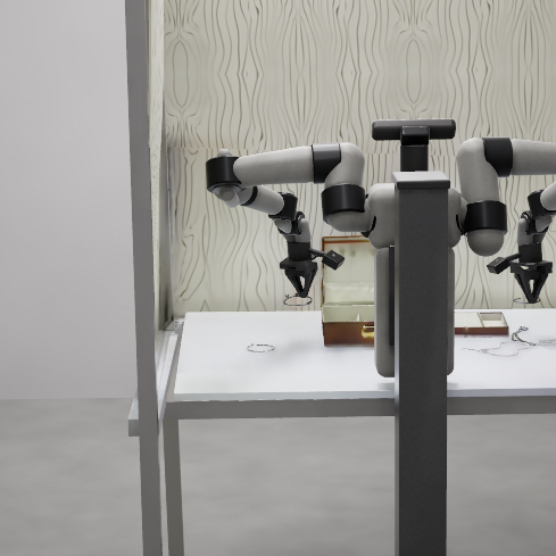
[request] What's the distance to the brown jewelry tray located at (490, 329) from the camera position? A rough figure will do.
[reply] About 4.2m.
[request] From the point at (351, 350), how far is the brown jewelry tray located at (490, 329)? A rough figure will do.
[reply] About 0.4m.
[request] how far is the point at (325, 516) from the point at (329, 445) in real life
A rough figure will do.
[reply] About 0.7m.
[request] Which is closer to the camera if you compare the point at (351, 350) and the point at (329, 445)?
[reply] The point at (351, 350).
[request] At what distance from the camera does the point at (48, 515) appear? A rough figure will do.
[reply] About 5.2m.
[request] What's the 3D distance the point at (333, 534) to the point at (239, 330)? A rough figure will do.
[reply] About 0.9m.
